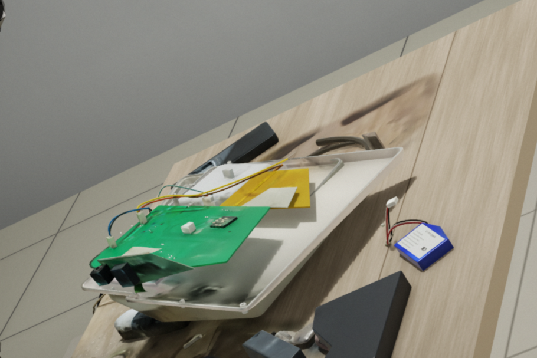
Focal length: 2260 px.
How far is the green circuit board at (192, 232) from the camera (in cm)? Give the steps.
True size ≈ 19.0 cm
Edges: (92, 269), (266, 206)
Size in the image = √((266 - 92)² + (269 - 206)²) = 185 px
Depth = focal length × true size / size in the image = 2260 × 19.0 / 185 = 232.1 cm
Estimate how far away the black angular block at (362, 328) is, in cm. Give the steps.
True size ≈ 7.9 cm
Edges: (324, 345), (404, 310)
Size in the image = √((404 - 324)² + (345 - 310)²) = 87 px
Depth = focal length × true size / size in the image = 2260 × 7.9 / 87 = 205.2 cm
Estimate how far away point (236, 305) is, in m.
2.148
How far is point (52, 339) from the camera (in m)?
4.061
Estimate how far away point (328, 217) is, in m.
2.253
